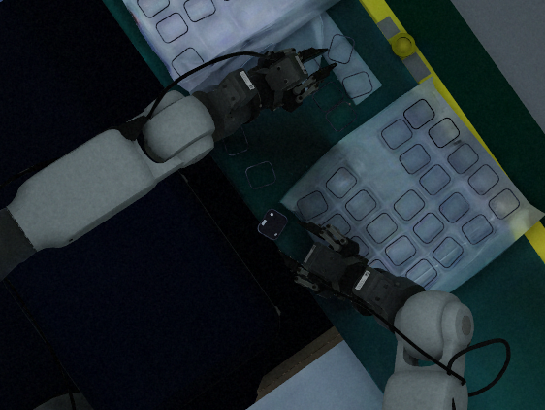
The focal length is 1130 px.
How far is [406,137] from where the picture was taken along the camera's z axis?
1.754m

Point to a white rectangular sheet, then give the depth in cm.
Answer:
(367,152), 175.7 cm

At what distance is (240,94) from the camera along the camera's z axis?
59.75 inches

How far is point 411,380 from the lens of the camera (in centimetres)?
143.7

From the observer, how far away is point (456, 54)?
1.770m

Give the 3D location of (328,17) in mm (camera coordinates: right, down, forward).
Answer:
(88, -294, 1777)

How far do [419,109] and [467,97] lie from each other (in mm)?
83

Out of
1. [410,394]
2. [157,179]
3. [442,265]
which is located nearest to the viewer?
[410,394]

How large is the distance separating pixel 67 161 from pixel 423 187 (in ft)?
1.856

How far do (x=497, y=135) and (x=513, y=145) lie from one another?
0.029m

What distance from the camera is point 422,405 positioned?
4.628 ft

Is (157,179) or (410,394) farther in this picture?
(157,179)

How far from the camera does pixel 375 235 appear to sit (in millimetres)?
1753

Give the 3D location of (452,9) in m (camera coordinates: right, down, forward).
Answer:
(0.285, -0.310, 1.772)

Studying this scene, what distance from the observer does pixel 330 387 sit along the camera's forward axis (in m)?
1.824

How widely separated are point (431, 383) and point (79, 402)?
111.1 cm

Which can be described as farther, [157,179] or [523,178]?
[523,178]

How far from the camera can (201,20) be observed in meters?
1.735
